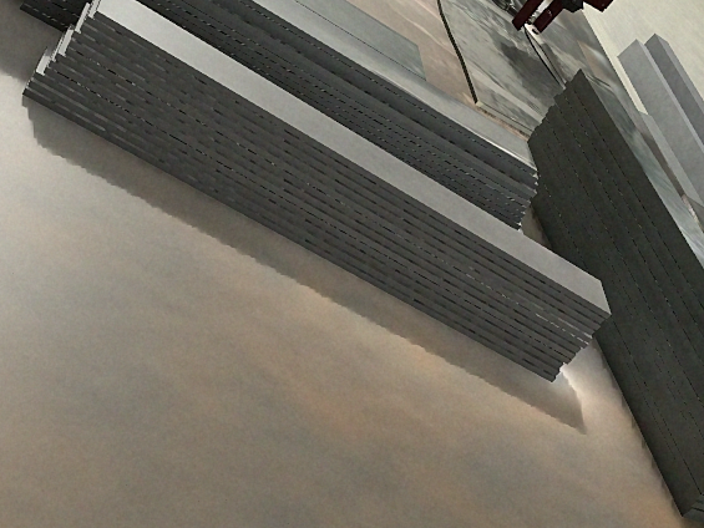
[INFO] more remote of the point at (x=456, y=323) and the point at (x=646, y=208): the point at (x=646, y=208)
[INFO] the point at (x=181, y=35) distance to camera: 83.6 cm
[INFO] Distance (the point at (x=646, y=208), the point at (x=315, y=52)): 36.5 cm
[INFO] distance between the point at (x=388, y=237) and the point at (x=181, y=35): 21.9 cm
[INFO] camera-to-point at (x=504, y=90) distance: 142.2 cm
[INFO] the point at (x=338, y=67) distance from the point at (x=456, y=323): 23.2 cm
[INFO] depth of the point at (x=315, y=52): 91.9 cm
